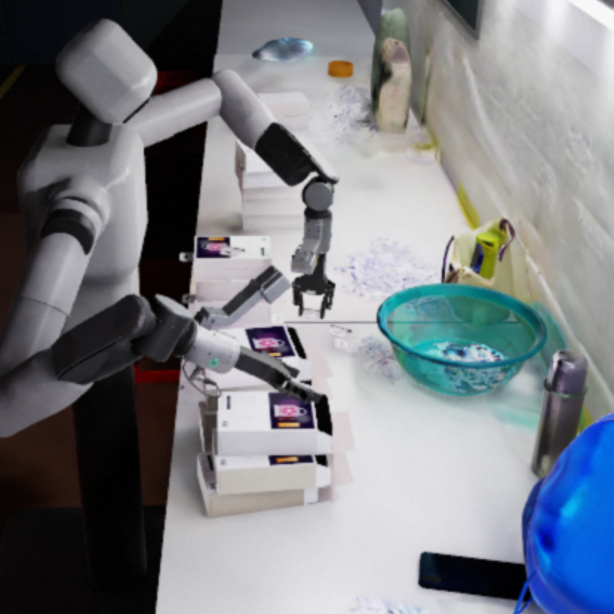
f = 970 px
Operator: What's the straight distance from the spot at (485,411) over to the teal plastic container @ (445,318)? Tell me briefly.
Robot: approx 1.0ft
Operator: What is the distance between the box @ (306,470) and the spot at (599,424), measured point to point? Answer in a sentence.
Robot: It comes to 1.6ft.
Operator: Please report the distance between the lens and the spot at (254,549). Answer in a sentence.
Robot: I'd estimate 5.0ft.
